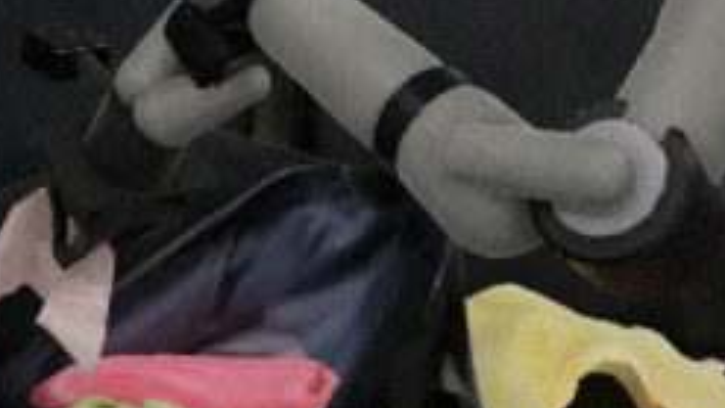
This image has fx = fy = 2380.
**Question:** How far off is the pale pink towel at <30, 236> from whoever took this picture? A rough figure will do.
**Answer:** 1.5 metres

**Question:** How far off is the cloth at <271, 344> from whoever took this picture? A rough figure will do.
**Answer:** 1.7 metres

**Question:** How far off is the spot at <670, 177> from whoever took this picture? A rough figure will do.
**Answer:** 1.2 metres

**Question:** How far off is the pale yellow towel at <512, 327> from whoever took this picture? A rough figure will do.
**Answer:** 1.8 metres

